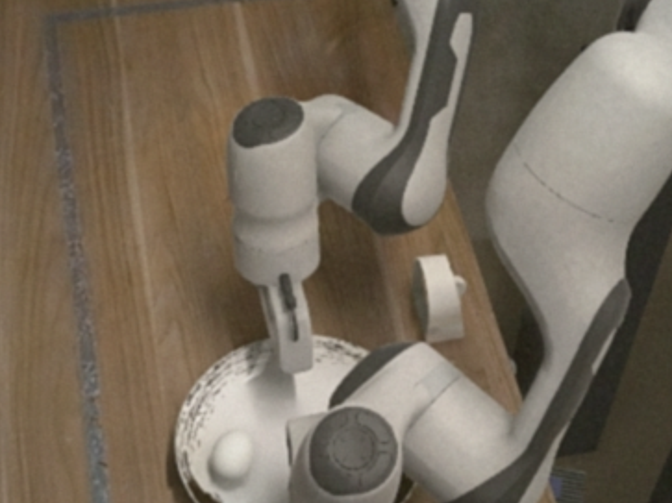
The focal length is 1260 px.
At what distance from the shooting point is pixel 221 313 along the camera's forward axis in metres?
1.457

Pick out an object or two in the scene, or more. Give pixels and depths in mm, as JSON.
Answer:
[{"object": "white egg", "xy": [234, 453], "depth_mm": 1250}, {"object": "white timer", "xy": [445, 322], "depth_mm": 1408}]

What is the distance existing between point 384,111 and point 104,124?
0.369 m

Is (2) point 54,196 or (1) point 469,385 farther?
(2) point 54,196

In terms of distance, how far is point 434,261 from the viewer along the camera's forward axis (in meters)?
1.401

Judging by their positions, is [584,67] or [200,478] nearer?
[584,67]

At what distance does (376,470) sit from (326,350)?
42.3cm

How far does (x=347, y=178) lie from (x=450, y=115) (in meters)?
0.116

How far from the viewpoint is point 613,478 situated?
231.0 cm

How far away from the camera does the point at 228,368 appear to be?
1355 millimetres

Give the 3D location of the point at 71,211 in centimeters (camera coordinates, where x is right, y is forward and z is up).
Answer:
(-32.7, 155.5, 4.9)

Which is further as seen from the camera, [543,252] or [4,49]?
[4,49]

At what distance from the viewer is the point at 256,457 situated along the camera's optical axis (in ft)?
4.251

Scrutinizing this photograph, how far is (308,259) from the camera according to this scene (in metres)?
1.265

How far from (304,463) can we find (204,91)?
2.728ft

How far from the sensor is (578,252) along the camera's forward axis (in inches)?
35.49

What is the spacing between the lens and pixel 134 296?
1.471m

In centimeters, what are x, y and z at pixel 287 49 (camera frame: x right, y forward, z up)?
(-6.7, 175.3, 28.1)
